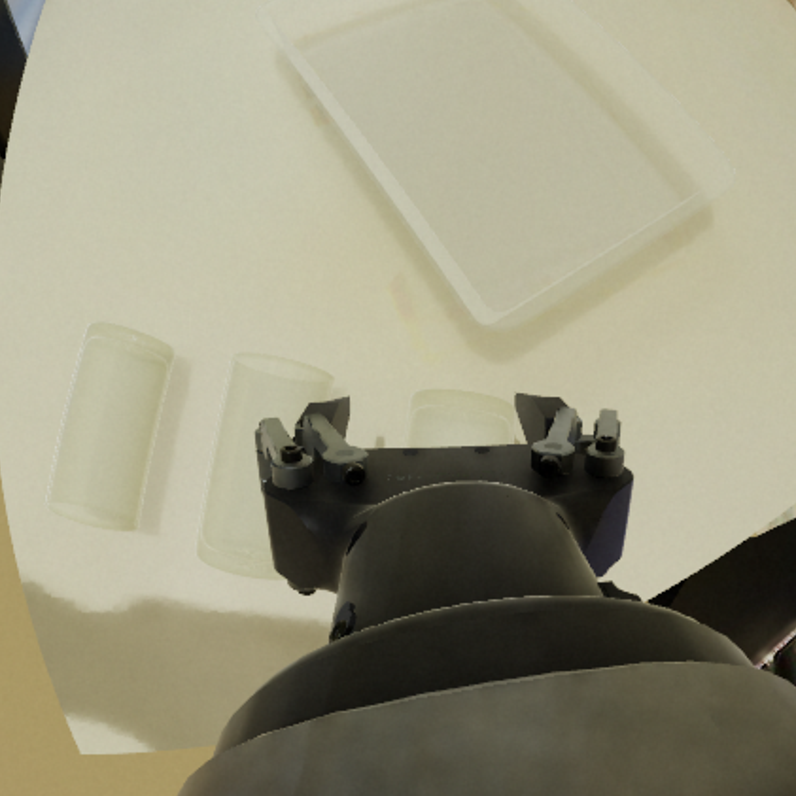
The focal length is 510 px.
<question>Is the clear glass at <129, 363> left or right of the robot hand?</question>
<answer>It's left for the clear glass at <129, 363>.</answer>
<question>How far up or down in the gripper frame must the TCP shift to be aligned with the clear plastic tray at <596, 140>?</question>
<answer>A correction of 16.7 centimeters up.</answer>
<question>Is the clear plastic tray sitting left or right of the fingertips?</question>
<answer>Right for the clear plastic tray.</answer>
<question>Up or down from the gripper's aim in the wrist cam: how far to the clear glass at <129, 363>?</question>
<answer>0.9 centimeters up in the wrist view.</answer>
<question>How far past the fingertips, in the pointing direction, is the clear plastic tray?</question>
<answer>17.8 centimeters forward.</answer>
